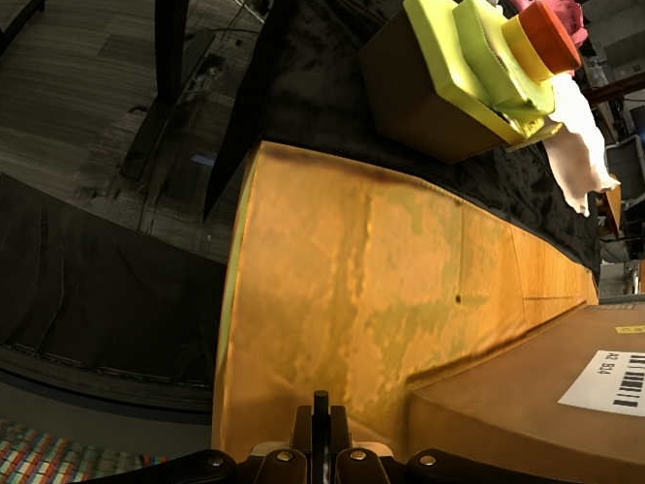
Say the depth of point (41, 247). Use meters.

0.646

What distance separates the emergency stop button at (425, 76) from the camera, in meters?

0.117

How much distance separates the camera from point (163, 73), in meters?

0.662

Give me the direct distance from point (16, 238) to the emergency stop button at (425, 76). Use meters.

1.149

In terms of distance from the camera, does point (445, 279) exceed point (16, 238)?

no

Which has more distance from the camera: point (213, 234) or point (593, 327)?

point (213, 234)

